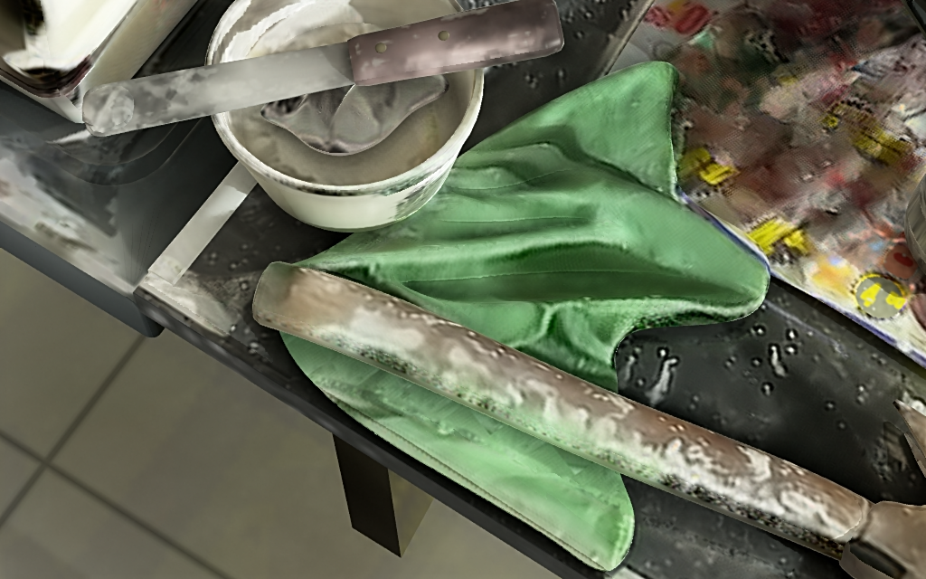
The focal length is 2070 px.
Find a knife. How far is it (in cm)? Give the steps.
Position in the image: (438, 55)
Edge pixels: (82, 110), (560, 22)
Size in the image = sqrt((560 - 82)**2 + (110 - 22)**2) = 486 px
True size ~ 20.1 cm
Distance from the camera = focal length * true size / size in the image = 2070 * 20.1 / 486 = 85.6 cm
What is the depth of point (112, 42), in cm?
89.1
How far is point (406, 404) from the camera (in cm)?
86.1
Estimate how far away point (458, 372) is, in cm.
84.2
